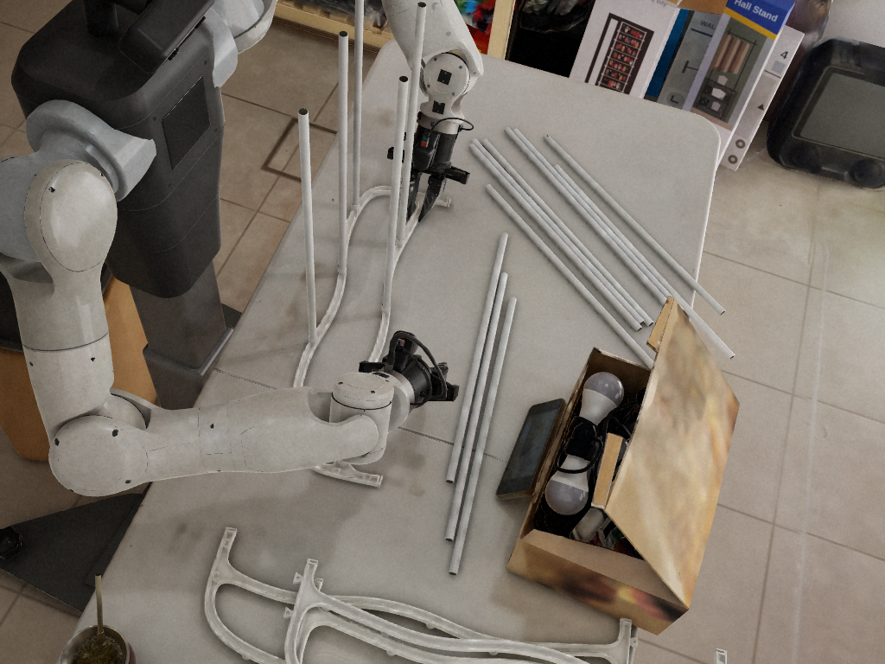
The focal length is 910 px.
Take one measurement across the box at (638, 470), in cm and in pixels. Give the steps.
True size: about 41.2 cm
Edges: (591, 605), (691, 323)
Apparent size = sqrt((691 - 591)^2 + (605 - 323)^2) = 299 px
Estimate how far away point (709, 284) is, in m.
2.53
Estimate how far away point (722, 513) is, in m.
2.16
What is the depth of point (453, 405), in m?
1.44
